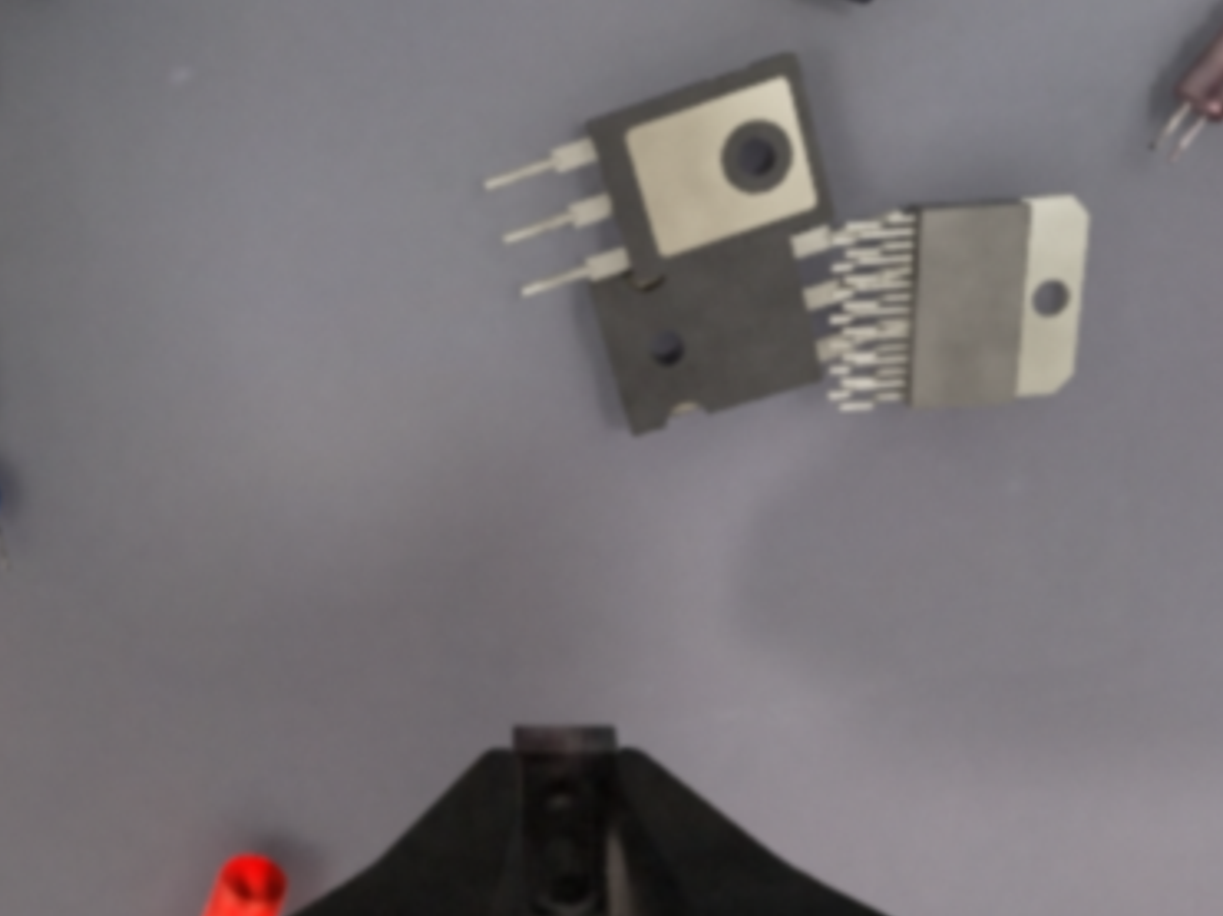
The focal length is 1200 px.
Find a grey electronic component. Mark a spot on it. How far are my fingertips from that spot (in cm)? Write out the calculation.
Where the fingertips would meet: pixel (563, 814), depth: about 10.2 cm
Grey electronic component: pixel (1016, 239), depth: about 11.5 cm
Forward = object depth - fingertip depth = 11.5 - 10.2 = 1.3 cm
Right of the fingertips: about 4.4 cm
Down from the fingertips: about -5.2 cm
Straight-line distance = sqrt(forward^2 + right^2 + down^2) = sqrt(1.3^2 + 4.4^2 + (-5.2)^2) = 6.9 cm
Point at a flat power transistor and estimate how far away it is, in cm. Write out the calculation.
Pixel: (666, 219)
Edge pixels: (502, 238), (816, 133)
Apparent size = sqrt((816 - 502)^2 + (238 - 133)^2) = 331 px
Real size: about 3.1 cm
Depth = focal length * real size / apparent size = 1200 * 3.1 / 331 = 11.2 cm
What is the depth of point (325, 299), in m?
0.12
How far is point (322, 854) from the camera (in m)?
0.15
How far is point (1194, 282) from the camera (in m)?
0.12
